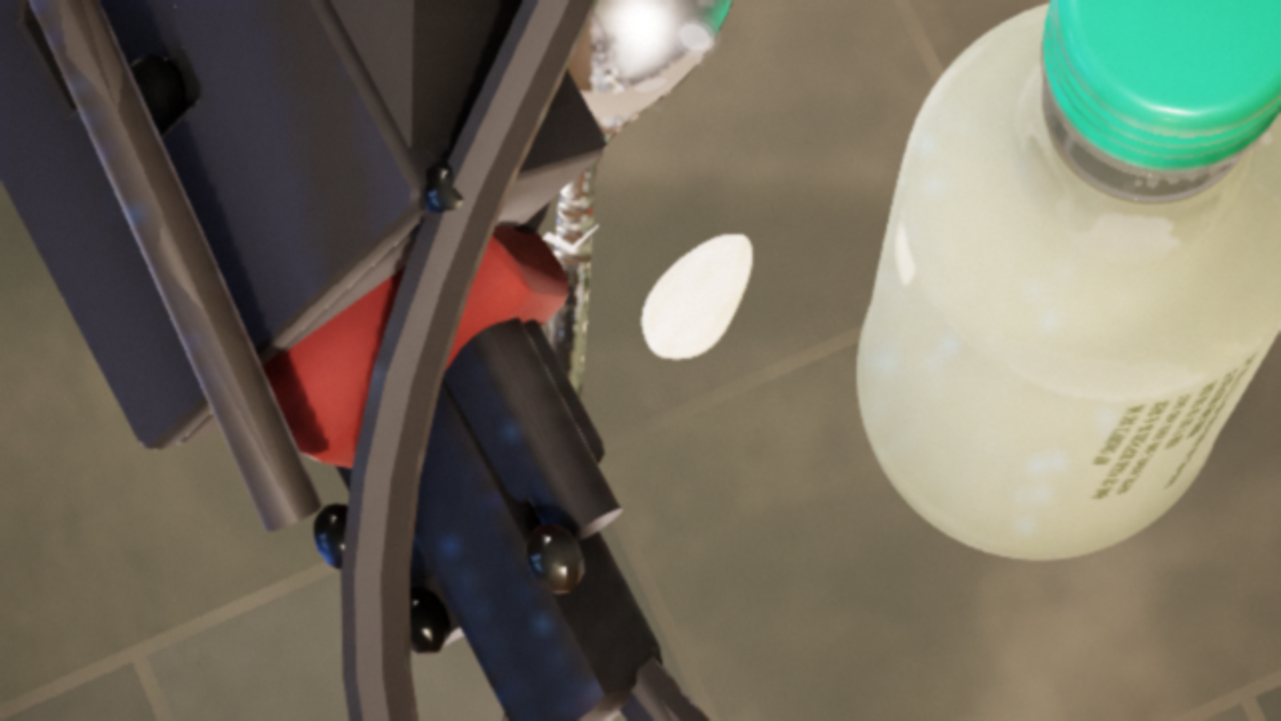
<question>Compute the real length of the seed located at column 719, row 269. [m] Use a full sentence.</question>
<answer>A ruler laid along the seed located at column 719, row 269 would read about 0.020 metres.</answer>
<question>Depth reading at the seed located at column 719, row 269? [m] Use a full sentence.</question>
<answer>The depth of the seed located at column 719, row 269 is 0.592 metres.</answer>
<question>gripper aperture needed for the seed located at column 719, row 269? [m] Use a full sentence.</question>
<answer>The estimated width of the seed located at column 719, row 269 is 0.011 metres.</answer>
